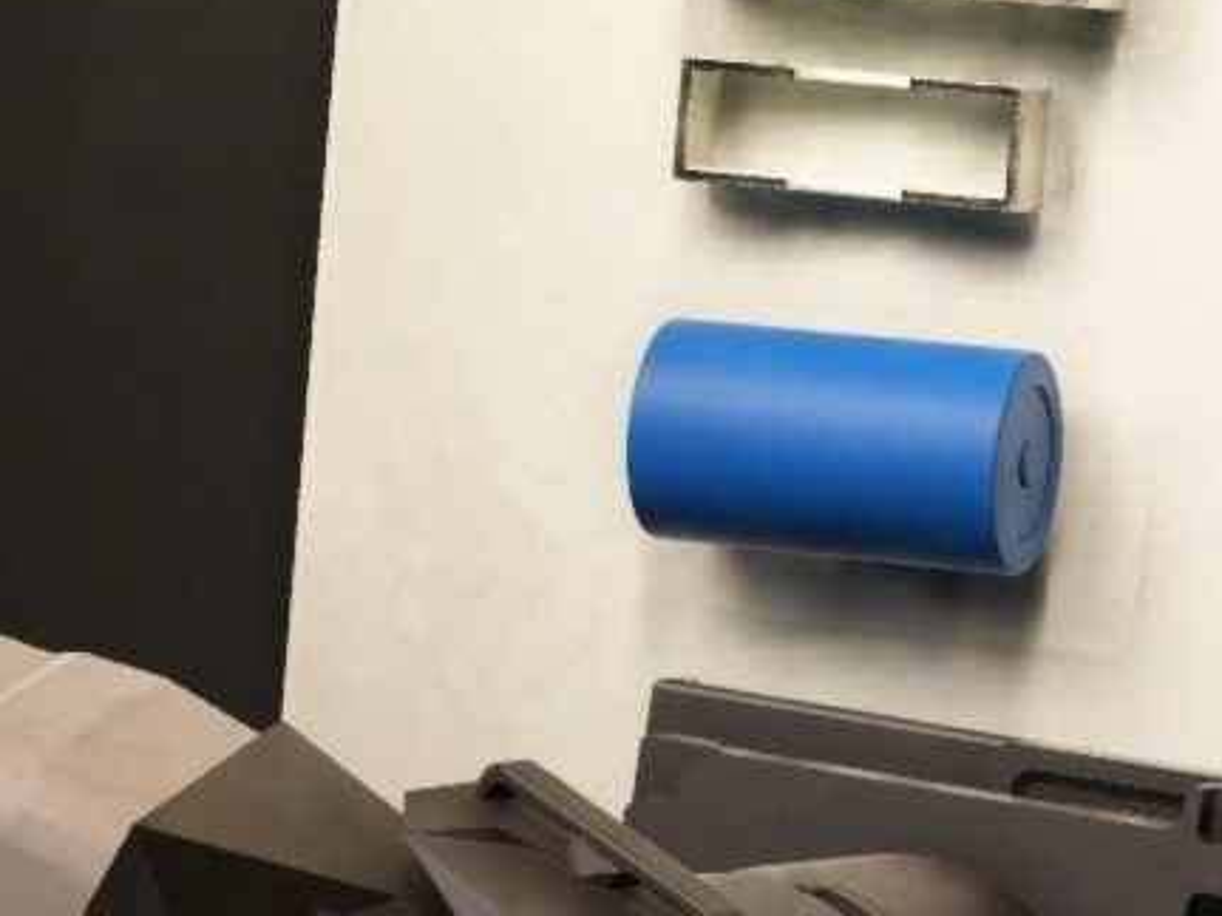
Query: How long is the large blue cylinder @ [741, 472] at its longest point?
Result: Approx. 6.5 centimetres.
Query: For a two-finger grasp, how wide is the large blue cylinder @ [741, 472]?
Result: Approx. 3.3 centimetres.
